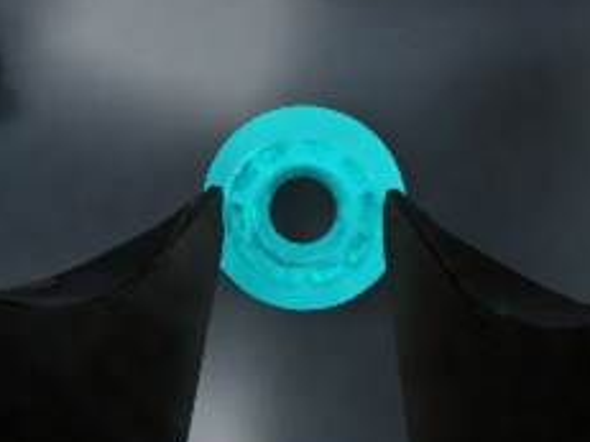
What depth does the camera see the spot at pixel (21, 346) at? Round it.
about 2 inches
Tell me the distance from the viewpoint to the spot at pixel (151, 420). Round it.
about 4 inches
Can you tell how far the spot at pixel (450, 374) is from the camera? Round it.
about 4 inches
I want to know how far the spot at pixel (481, 356) is from the camera. Round it.
about 3 inches
Report the depth value at the spot at pixel (154, 358). Round it.
about 4 inches
In this picture, how far from the camera is the spot at pixel (448, 282)? Round it.
about 4 inches
